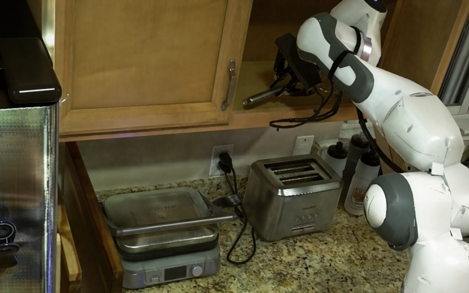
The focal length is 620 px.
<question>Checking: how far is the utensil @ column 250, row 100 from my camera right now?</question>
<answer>It's roughly 1.43 m from the lens.</answer>
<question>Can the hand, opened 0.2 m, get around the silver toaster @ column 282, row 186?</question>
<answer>No.</answer>
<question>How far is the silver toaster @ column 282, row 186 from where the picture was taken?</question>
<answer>Around 1.81 m.</answer>
